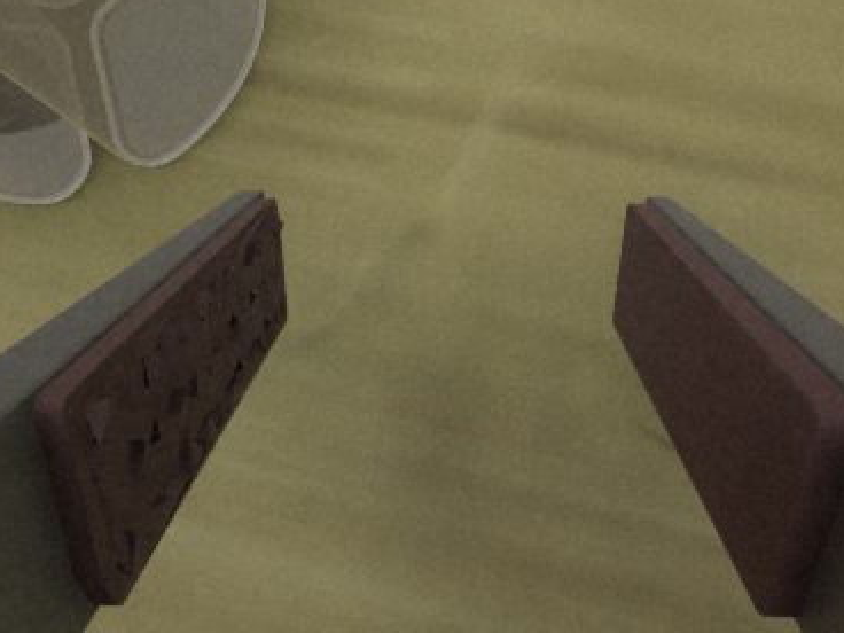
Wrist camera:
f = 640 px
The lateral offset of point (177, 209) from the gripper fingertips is 7.9 centimetres left.
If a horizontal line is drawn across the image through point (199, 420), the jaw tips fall above it.
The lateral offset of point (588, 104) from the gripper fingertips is 3.7 centimetres right.
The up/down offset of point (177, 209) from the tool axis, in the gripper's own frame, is 1.6 centimetres down.
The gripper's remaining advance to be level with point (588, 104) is 9.5 centimetres.
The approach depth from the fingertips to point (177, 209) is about 8.6 centimetres.
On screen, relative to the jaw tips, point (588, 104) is higher.
